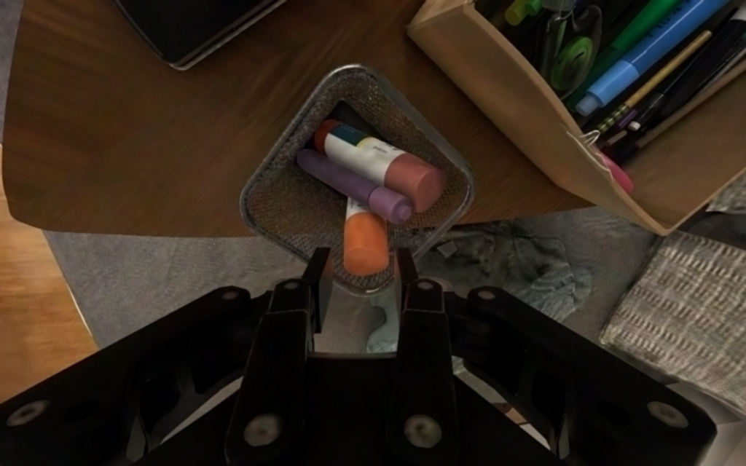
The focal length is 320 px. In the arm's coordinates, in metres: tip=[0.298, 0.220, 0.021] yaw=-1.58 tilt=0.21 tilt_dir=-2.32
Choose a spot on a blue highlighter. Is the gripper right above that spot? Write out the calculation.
Blue highlighter: pixel (615, 76)
Spot straight below the gripper: (354, 231)
Offset right in the image ~ 0.169 m
Offset up in the image ~ 0.082 m
Image right, in the arm's axes = (cos(yaw), sin(yaw)) = (cos(-1.58), sin(-1.58)) = (-0.009, -1.000)
Image up, in the arm's axes = (-sin(yaw), cos(yaw)) = (1.000, -0.009)
Move = offset right * image right + offset up * image up = 0.169 * (-0.009, -1.000) + 0.082 * (1.000, -0.009) = (0.080, -0.170) m
Goal = tip + move = (0.298, 0.220) + (0.080, -0.170) = (0.378, 0.050) m
Distance to move = sqrt(0.080**2 + (-0.170)**2) = 0.188 m
Lined up (within 0.02 m)? 0.188 >= 0.02, so no
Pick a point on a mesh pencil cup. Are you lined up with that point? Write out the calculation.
Mesh pencil cup: pixel (317, 96)
Spot straight below the gripper: (354, 231)
Offset right in the image ~ -0.017 m
Offset up in the image ~ 0.074 m
Image right, in the arm's axes = (cos(yaw), sin(yaw)) = (cos(-1.58), sin(-1.58)) = (-0.009, -1.000)
Image up, in the arm's axes = (-sin(yaw), cos(yaw)) = (1.000, -0.009)
Move = offset right * image right + offset up * image up = -0.017 * (-0.009, -1.000) + 0.074 * (1.000, -0.009) = (0.074, 0.016) m
Goal = tip + move = (0.298, 0.220) + (0.074, 0.016) = (0.372, 0.236) m
Distance to move = sqrt(0.074**2 + 0.016**2) = 0.076 m
Lined up (within 0.02 m)? 0.076 >= 0.02, so no
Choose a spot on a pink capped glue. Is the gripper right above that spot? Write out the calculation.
Pink capped glue: pixel (356, 146)
Spot straight below the gripper: (354, 231)
Offset right in the image ~ 0.006 m
Offset up in the image ~ 0.041 m
Image right, in the arm's axes = (cos(yaw), sin(yaw)) = (cos(-1.58), sin(-1.58)) = (-0.009, -1.000)
Image up, in the arm's axes = (-sin(yaw), cos(yaw)) = (1.000, -0.009)
Move = offset right * image right + offset up * image up = 0.006 * (-0.009, -1.000) + 0.041 * (1.000, -0.009) = (0.041, -0.006) m
Goal = tip + move = (0.298, 0.220) + (0.041, -0.006) = (0.339, 0.214) m
Distance to move = sqrt(0.041**2 + (-0.006)**2) = 0.041 m
Lined up (within 0.02 m)? 0.041 >= 0.02, so no
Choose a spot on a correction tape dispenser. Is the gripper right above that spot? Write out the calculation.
Correction tape dispenser: pixel (560, 46)
Spot straight below the gripper: (354, 231)
Offset right in the image ~ 0.122 m
Offset up in the image ~ 0.097 m
Image right, in the arm's axes = (cos(yaw), sin(yaw)) = (cos(-1.58), sin(-1.58)) = (-0.009, -1.000)
Image up, in the arm's axes = (-sin(yaw), cos(yaw)) = (1.000, -0.009)
Move = offset right * image right + offset up * image up = 0.122 * (-0.009, -1.000) + 0.097 * (1.000, -0.009) = (0.096, -0.123) m
Goal = tip + move = (0.298, 0.220) + (0.096, -0.123) = (0.394, 0.097) m
Distance to move = sqrt(0.096**2 + (-0.123)**2) = 0.156 m
Lined up (within 0.02 m)? 0.156 >= 0.02, so no
